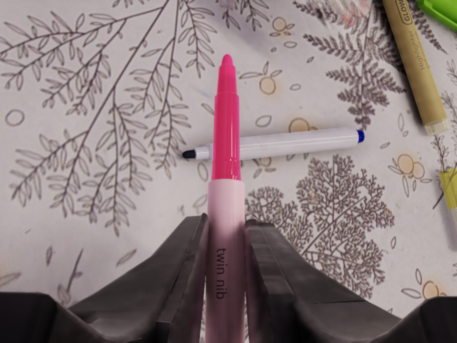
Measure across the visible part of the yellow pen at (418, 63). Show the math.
True size ≈ 1.2 cm
Edge pixels: (404, 68), (427, 61)
Size in the image = √((427 - 404)² + (68 - 61)²) = 24 px
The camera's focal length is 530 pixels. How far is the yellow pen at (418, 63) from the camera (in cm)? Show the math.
Depth = focal length × true size / size in the image = 530 × 1.2 / 24 = 26.5 cm
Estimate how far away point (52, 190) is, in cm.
18.9
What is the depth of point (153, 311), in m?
0.078
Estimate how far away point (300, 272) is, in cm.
10.2
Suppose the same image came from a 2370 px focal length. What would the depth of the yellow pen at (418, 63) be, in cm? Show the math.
Depth = focal length × true size / size in the image = 2370 × 1.2 / 24 = 118.5 cm
